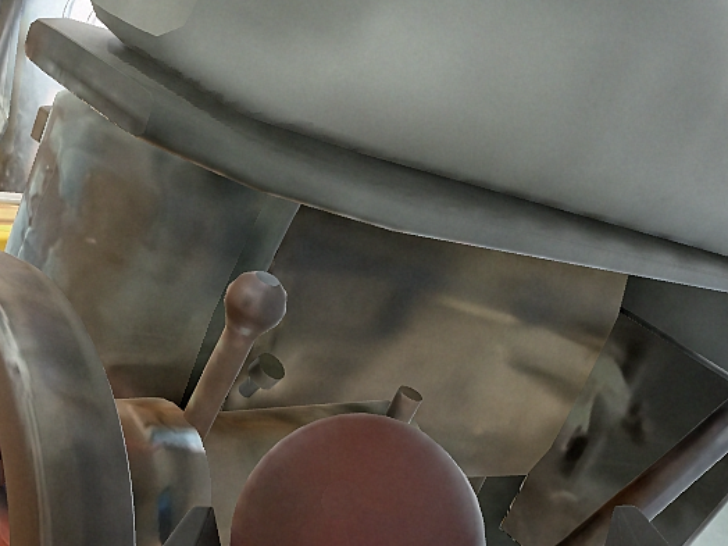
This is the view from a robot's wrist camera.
Question: How far is the spot at x=681, y=164 from where the picture was taken? Measure in centimetres.
Answer: 39.2 centimeters

Question: Compute the depth of the spot at x=691, y=295 in camera coordinates. Measure in centimetres.
Answer: 52.7 centimeters

Question: What's the camera's distance to the spot at x=172, y=50? Measure in centimetres.
Answer: 25.7 centimeters

Question: So how far away from us is the spot at x=645, y=336 in this picture? Measure in centimetres.
Answer: 52.3 centimeters

Question: Based on this photo, what's the distance between the spot at x=172, y=50 and the spot at x=72, y=523? Measure in centimetres.
Answer: 15.5 centimeters

Question: How much farther away does the spot at x=74, y=134 sit than the spot at x=271, y=539? Measure in centimetres.
Answer: 16.9 centimeters

Question: What's the depth of the spot at x=72, y=523 in this frame? Measure in centimetres.
Answer: 15.3 centimeters

